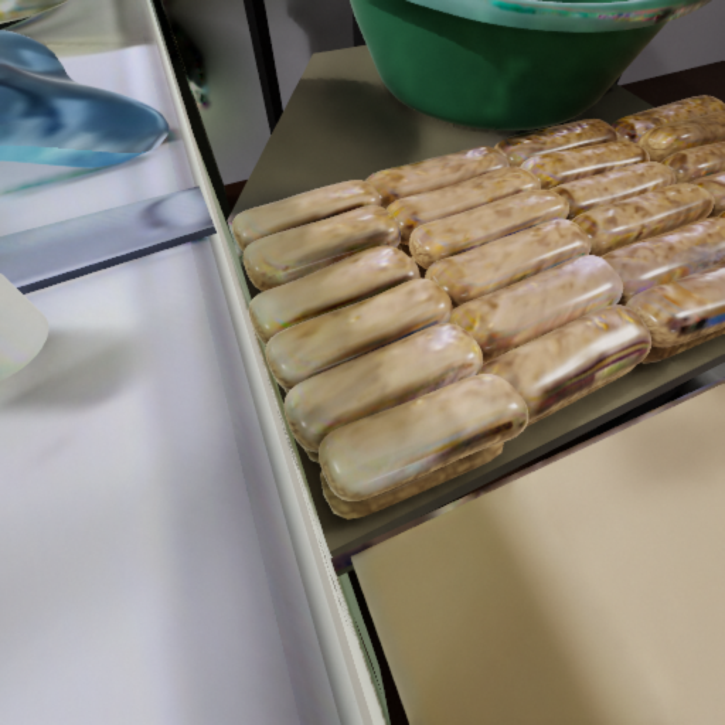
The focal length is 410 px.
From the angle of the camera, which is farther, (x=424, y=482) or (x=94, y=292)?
(x=424, y=482)

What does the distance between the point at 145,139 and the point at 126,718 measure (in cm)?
24.5

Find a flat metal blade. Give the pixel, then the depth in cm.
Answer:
(81,240), 17.8 cm

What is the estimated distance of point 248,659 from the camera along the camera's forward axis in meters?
0.097

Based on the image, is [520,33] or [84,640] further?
[520,33]

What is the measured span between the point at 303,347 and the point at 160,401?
163 millimetres

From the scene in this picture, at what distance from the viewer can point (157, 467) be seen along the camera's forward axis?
12.4 cm

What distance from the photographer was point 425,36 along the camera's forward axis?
0.476 metres

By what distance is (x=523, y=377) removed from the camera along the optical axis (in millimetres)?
285

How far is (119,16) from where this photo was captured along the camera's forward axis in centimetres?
35.5

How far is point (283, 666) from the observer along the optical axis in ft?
0.317

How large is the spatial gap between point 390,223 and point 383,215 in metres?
0.011

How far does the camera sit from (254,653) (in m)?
0.098

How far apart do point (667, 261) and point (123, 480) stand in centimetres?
40.9

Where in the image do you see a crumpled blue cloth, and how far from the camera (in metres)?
(46,99), 0.202 metres

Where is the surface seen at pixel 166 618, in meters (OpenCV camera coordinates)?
(-0.049, 0.063, 0.102)

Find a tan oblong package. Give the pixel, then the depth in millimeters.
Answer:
[367, 392], 276 millimeters

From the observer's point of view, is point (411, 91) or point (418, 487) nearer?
point (418, 487)

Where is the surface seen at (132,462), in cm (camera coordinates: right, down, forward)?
(-7.0, 3.0, 12.5)

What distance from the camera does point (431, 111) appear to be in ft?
1.883
